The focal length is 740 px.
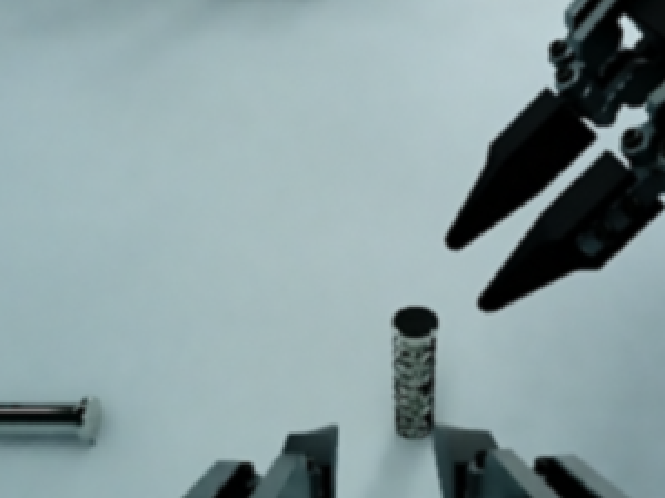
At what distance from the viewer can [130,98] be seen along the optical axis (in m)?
0.564

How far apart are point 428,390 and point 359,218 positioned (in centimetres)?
15.9

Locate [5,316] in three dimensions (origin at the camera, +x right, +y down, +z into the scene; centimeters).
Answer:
(-15.8, 3.3, 37.5)

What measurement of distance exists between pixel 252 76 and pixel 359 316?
0.960ft

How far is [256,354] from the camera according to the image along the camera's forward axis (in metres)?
0.341

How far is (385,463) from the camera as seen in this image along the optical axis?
0.945 ft

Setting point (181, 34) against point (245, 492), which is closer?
point (245, 492)

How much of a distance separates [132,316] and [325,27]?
38.3cm

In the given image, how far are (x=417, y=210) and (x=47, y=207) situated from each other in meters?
0.218

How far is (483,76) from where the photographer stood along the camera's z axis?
1.846 ft

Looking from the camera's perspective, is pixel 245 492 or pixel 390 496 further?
pixel 390 496

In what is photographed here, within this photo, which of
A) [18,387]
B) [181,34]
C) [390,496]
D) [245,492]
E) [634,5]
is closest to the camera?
[245,492]

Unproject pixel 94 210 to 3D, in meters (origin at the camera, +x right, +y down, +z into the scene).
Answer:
(-0.138, -0.023, 0.446)

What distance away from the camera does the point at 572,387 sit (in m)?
0.311

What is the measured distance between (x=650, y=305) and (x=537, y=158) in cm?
15.6

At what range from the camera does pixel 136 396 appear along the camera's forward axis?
1.070 ft

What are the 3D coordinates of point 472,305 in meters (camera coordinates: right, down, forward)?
(0.069, 0.028, 0.357)

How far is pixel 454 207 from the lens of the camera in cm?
42.4

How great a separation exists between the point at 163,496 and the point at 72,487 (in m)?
0.036

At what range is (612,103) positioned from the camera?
0.230m

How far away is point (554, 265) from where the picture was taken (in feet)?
0.692

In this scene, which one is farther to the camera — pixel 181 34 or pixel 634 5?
pixel 181 34

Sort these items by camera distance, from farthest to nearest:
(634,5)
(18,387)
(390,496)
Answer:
(18,387), (390,496), (634,5)
